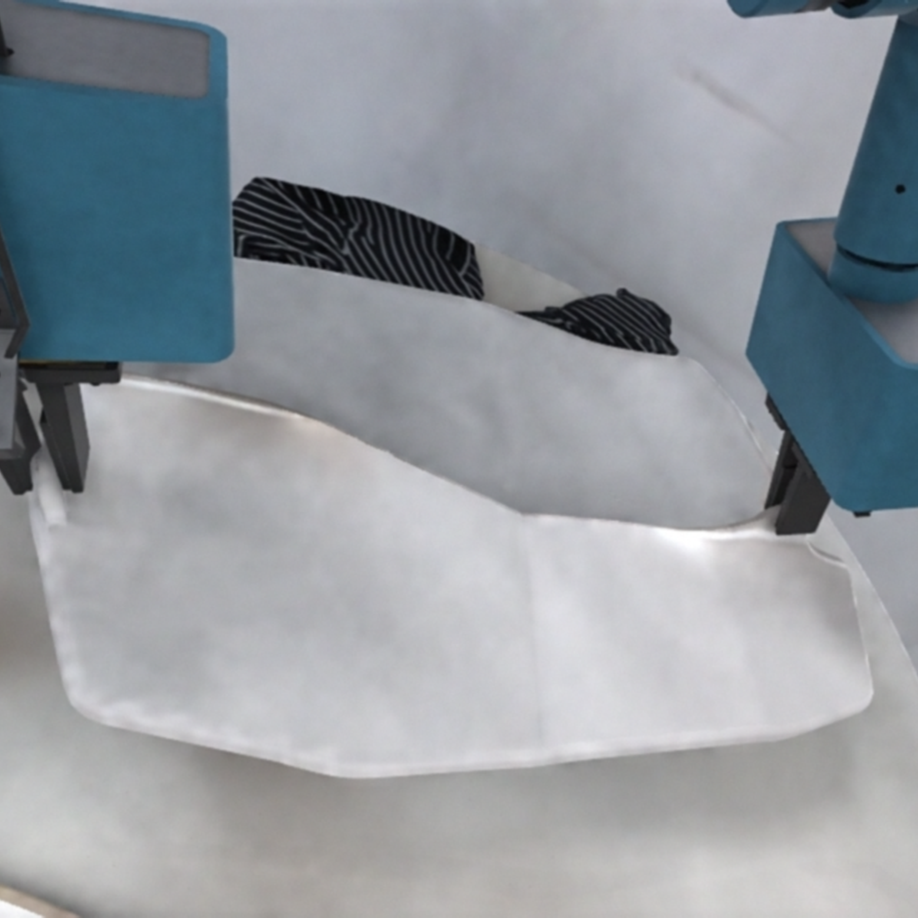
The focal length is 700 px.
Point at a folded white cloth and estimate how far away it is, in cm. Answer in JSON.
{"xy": [742, 631], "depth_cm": 39.1}
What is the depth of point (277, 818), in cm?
34.4
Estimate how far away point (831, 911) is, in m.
0.432
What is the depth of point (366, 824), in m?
0.358
